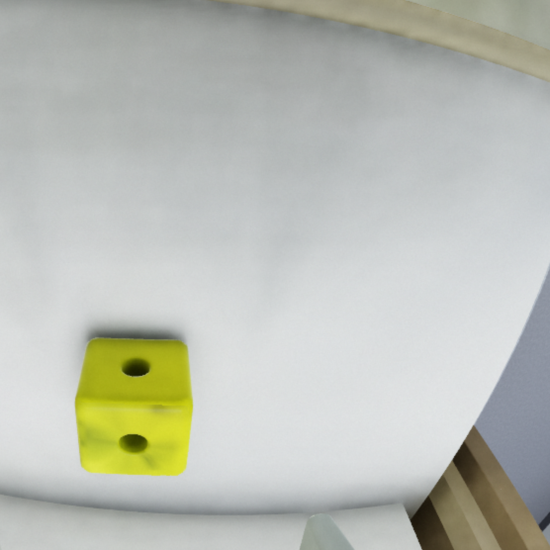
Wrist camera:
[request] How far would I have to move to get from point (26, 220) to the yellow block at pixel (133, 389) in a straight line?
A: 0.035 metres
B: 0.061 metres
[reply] B: 0.061 metres
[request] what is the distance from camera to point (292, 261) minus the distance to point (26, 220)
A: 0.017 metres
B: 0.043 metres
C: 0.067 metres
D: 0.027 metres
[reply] D: 0.027 metres
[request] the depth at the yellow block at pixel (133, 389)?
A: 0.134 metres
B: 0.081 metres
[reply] A: 0.134 metres
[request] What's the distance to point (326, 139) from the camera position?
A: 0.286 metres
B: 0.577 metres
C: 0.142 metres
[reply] C: 0.142 metres
